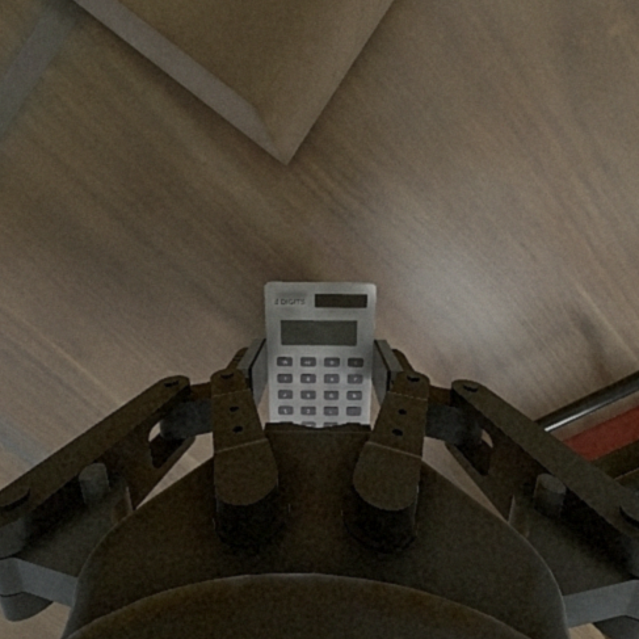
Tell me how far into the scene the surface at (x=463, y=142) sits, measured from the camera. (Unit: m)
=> 0.160
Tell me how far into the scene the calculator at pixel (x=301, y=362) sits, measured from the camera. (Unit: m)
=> 0.152
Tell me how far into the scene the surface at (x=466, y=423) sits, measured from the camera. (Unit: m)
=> 0.103
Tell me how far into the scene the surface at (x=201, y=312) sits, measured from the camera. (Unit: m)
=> 0.193
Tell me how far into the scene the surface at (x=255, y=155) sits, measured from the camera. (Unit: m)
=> 0.162
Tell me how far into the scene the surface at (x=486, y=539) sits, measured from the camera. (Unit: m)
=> 0.058
